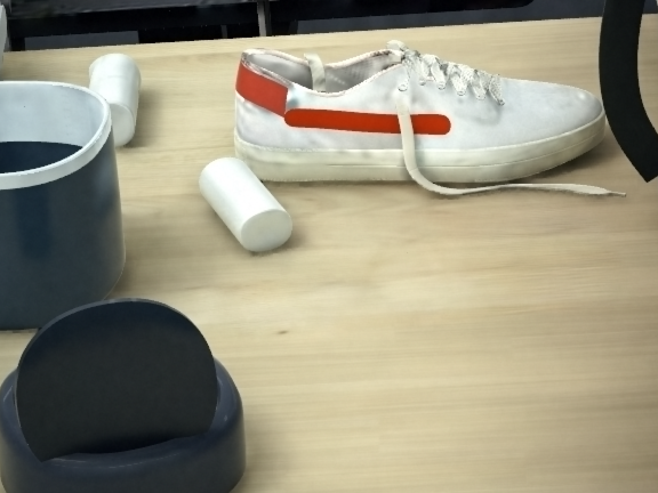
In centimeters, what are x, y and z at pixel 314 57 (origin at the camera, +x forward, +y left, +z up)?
(202.2, 0.9, 12.4)

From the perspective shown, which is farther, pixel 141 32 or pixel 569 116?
pixel 141 32

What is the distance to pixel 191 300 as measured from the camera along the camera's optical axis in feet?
6.18

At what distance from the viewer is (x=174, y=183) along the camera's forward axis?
2020 millimetres

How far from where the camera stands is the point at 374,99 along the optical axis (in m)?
1.98

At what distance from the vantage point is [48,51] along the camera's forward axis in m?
2.21

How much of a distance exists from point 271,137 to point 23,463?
0.40 metres

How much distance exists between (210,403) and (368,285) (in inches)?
9.77

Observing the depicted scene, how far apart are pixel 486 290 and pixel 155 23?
1.786 feet

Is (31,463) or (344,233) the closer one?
(31,463)

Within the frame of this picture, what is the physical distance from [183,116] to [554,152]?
273mm

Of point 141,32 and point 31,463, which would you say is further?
point 141,32

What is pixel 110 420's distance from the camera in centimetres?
164.9

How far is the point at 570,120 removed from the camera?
1987 mm

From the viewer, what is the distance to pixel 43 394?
5.353 feet

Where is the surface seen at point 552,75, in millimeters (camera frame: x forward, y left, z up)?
(2118, -153, 117)

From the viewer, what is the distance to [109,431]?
1.65 meters
